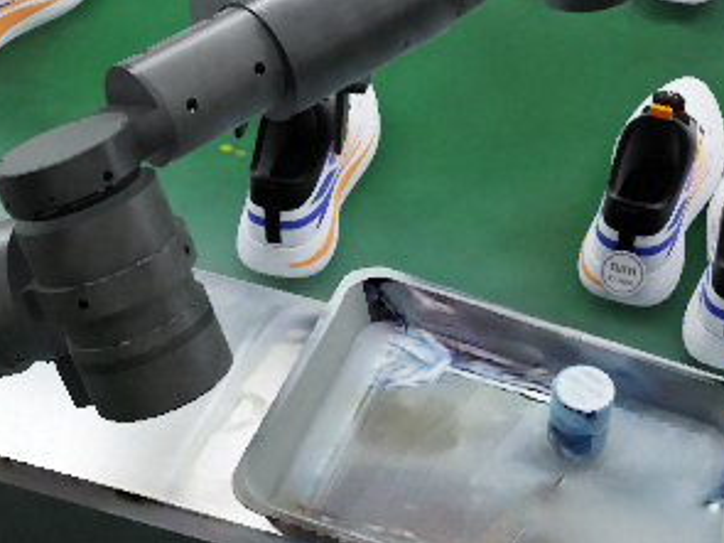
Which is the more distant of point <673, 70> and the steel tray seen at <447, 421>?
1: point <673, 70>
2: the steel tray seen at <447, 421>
1
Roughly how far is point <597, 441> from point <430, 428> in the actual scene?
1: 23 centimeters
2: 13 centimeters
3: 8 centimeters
2
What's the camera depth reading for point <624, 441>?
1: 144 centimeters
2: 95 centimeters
1
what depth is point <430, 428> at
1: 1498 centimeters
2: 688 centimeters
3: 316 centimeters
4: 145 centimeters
4
